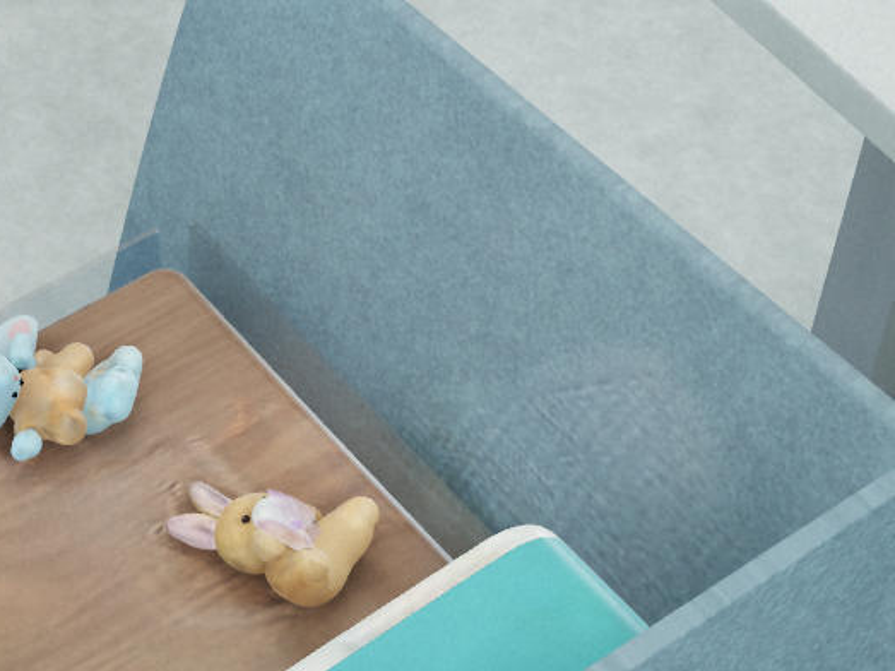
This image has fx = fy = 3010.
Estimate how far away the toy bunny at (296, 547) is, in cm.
128.8
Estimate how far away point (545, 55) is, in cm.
239.2
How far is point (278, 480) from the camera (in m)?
1.307
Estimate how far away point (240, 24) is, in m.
1.335
